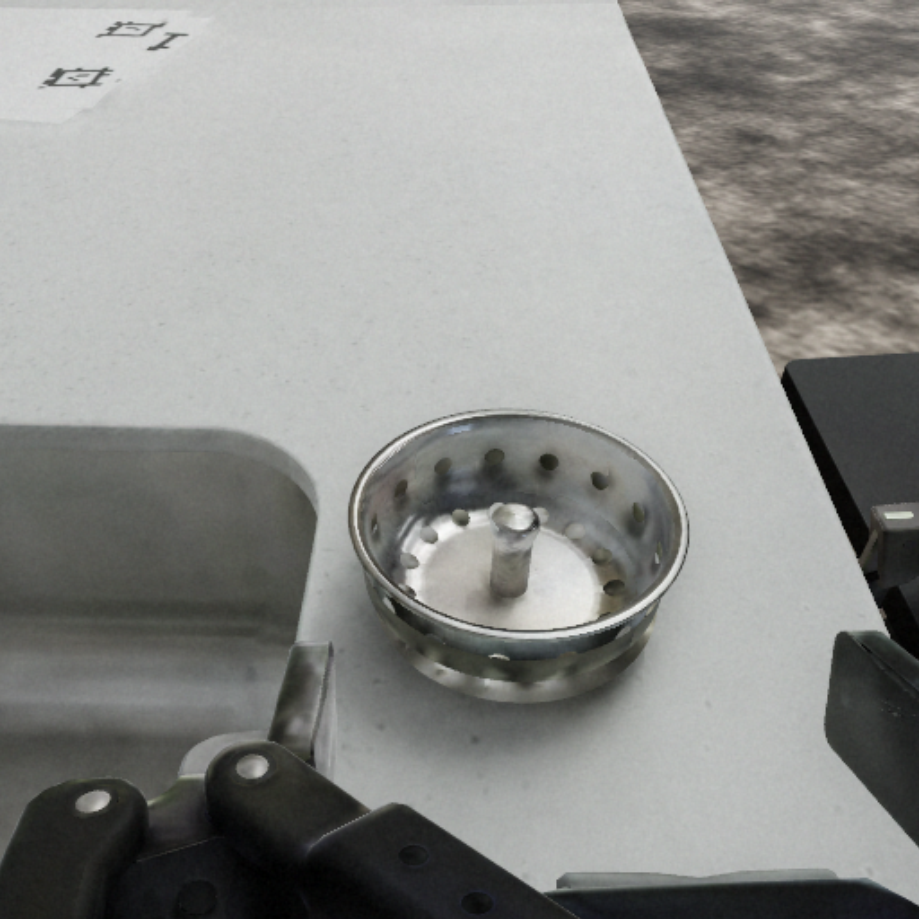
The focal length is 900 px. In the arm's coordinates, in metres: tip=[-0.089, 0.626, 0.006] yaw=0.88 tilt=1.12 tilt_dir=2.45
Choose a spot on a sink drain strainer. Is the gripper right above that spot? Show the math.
Sink drain strainer: pixel (446, 557)
Where the gripper would land: (545, 779)
Error right in the image ~ -0.018 m
Error up in the image ~ 0.066 m
Image right, in the arm's axes = (cos(yaw), sin(yaw)) = (cos(0.88), sin(0.88)) = (0.637, 0.771)
Image up, in the arm's axes = (-sin(yaw), cos(yaw)) = (-0.771, 0.637)
Move = error right * image right + error up * image up = -0.018 * (0.637, 0.771) + 0.066 * (-0.771, 0.637) = (-0.062, 0.028) m
Goal = tip + move = (-0.089, 0.626) + (-0.062, 0.028) = (-0.151, 0.654) m
Length of the move = sqrt((-0.062)**2 + 0.028**2) = 0.068 m
Lined up (within 0.02 m)? 0.068 >= 0.02, so no
